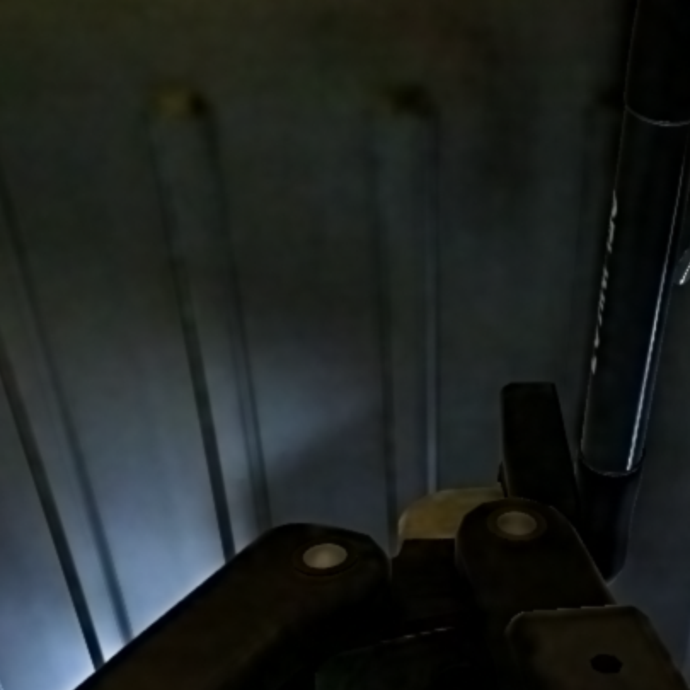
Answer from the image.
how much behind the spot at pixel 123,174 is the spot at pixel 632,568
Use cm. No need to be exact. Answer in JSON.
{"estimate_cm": 6}

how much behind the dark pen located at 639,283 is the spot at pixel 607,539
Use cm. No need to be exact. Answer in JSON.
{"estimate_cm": 4}

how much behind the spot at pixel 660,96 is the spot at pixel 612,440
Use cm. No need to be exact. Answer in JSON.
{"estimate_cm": 5}

